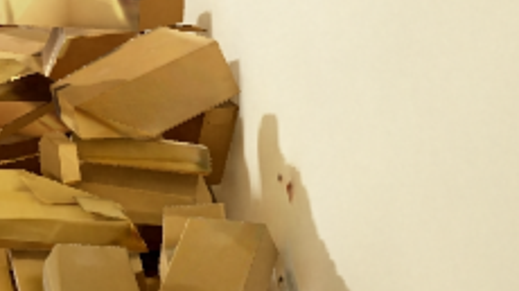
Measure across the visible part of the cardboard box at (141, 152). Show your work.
True span ≈ 22.9 cm
Opposite edges: (40, 160), (207, 147)
Span in pixels = √((207 − 40)² + (160 − 147)²) = 168 px
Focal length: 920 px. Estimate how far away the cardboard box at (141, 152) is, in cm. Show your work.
Distance = focal length × true span / span in pixels = 920 × 22.9 / 168 = 125.4 cm
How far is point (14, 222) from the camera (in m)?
1.100
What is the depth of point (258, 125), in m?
1.214
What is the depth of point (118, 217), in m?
1.129
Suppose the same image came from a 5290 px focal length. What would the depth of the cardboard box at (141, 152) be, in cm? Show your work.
Distance = focal length × true span / span in pixels = 5290 × 22.9 / 168 = 721.1 cm
